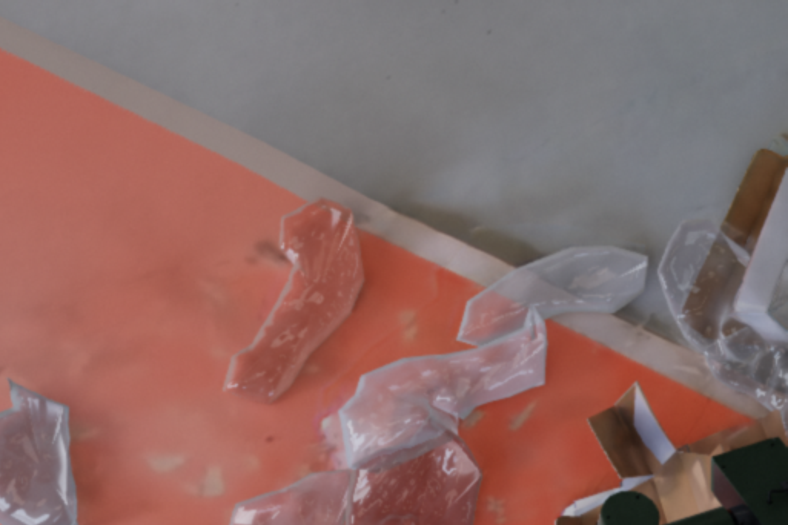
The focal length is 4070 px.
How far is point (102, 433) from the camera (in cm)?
459.4
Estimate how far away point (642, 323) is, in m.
4.227
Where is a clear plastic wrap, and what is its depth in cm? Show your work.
Position in the image: (266, 376)
Endpoints: (267, 403), (339, 202)
Size in the image = sqrt((339 - 267)^2 + (403 - 202)^2) = 214 px
Real size: about 25.0 cm
Depth = focal length * real size / size in the image = 4070 * 25.0 / 214 = 475.5 cm
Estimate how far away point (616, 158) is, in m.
4.363
